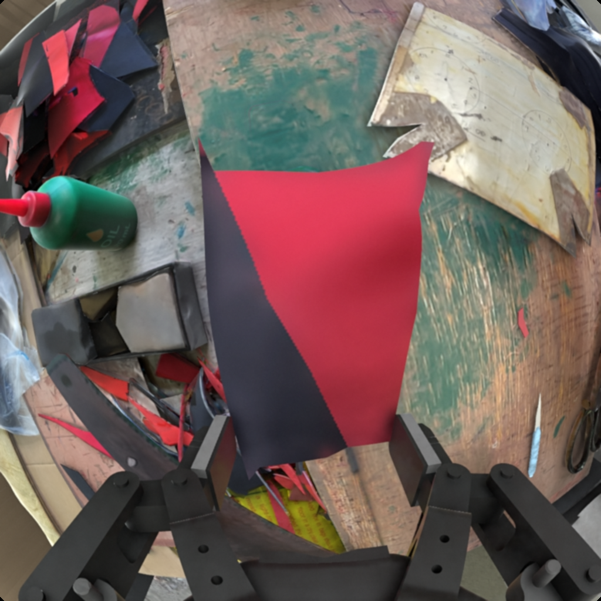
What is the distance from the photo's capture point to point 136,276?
0.201 metres

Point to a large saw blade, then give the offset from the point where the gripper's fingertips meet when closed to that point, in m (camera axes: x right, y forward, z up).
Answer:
(100, 418), offset (-0.126, 0.019, -0.013)

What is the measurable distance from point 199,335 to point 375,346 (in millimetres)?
158

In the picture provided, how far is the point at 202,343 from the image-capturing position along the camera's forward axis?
224mm

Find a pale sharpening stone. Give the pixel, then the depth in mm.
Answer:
(154, 315), 201 mm

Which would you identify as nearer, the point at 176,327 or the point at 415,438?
the point at 415,438

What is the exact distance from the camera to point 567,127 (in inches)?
5.81

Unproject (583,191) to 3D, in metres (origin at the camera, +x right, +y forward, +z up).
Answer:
(0.248, 0.156, 0.096)

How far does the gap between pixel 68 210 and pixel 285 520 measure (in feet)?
1.055

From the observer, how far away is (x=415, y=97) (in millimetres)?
158

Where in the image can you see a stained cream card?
(524, 164)

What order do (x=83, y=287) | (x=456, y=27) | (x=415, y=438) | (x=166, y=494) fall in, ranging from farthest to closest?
(x=83, y=287) → (x=456, y=27) → (x=415, y=438) → (x=166, y=494)

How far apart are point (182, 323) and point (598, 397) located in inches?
15.55

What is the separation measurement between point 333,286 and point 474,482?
0.085 m

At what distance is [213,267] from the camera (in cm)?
10.1

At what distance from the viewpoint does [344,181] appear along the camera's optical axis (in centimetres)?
9.5

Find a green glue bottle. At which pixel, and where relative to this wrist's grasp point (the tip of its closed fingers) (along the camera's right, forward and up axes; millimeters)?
(67, 220), offset (-161, 28, 111)

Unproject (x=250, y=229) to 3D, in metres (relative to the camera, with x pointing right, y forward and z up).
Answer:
(-0.018, 0.099, 0.025)

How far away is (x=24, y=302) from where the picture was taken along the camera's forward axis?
0.225m

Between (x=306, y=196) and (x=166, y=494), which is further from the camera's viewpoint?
(x=306, y=196)

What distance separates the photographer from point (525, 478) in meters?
0.060
